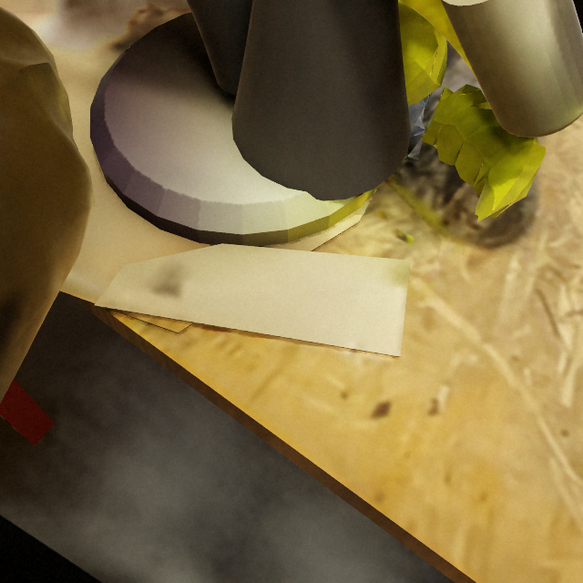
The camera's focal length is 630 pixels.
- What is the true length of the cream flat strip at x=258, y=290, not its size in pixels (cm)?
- 11.8 cm
